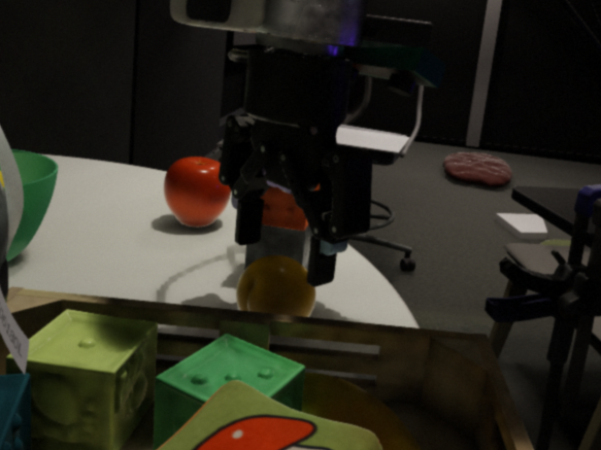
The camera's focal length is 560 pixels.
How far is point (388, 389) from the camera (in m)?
0.358
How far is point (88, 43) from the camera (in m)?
2.089
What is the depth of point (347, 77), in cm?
40.1
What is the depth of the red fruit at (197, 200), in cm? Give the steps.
True size: about 8.0 cm
Opposite edges: (197, 156), (197, 226)
Size in pixels = 226 - 156 = 70 px
Depth = focal length * true size / size in pixels = 560 * 8.0 / 70 = 64.0 cm
